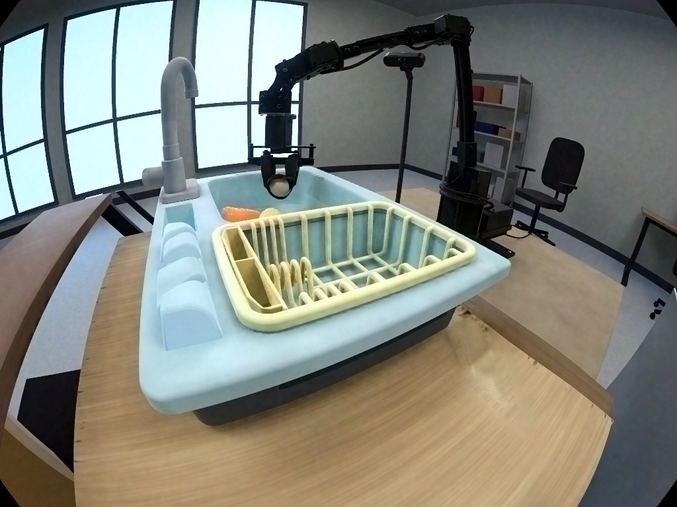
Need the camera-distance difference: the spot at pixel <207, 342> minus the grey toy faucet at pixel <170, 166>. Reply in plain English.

My estimate is -0.165 metres.

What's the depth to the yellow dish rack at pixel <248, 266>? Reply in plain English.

Depth: 0.176 metres.

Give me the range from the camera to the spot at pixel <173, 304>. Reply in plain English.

Somewhere near 0.110 metres.

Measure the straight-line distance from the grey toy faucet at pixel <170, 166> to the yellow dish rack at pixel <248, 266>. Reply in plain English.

0.209 metres or so.

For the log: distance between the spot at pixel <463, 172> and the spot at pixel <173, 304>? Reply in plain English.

Close to 0.481 metres.

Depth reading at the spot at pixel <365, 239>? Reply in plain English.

Close to 0.306 metres.

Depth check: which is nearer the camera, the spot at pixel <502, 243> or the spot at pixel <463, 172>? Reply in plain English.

That's the spot at pixel <463, 172>.

